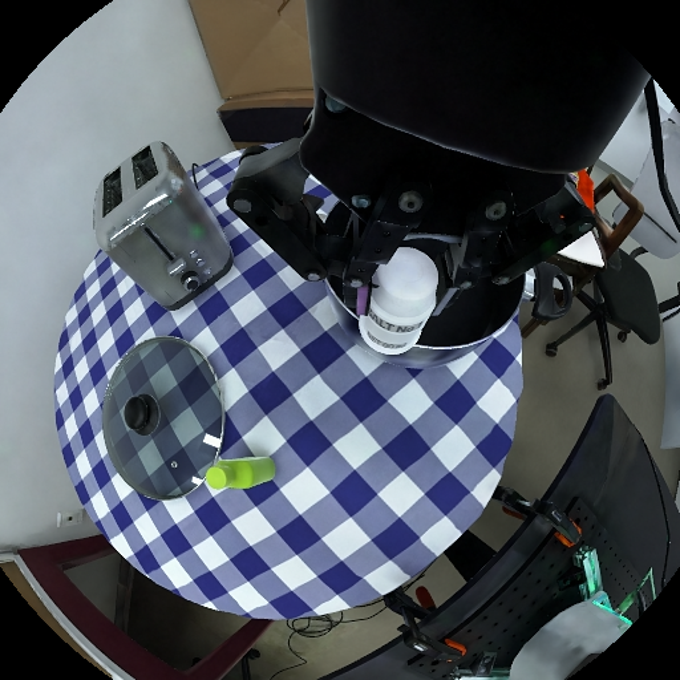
Would the silver toaster near x=142, y=222 be farther from the viewpoint than the glass pot lid near x=158, y=412? Answer yes or no.
=> No
Would the green bottle near x=234, y=478 be farther from the viewpoint than the surface at x=505, y=266? Answer yes or no.
=> Yes
Would the surface at x=541, y=373 be farther from the viewpoint than the surface at x=282, y=453? Answer yes or no.
=> Yes
Would the surface at x=460, y=594 be farther from the viewpoint than the surface at x=478, y=331? Answer yes or no.
=> No
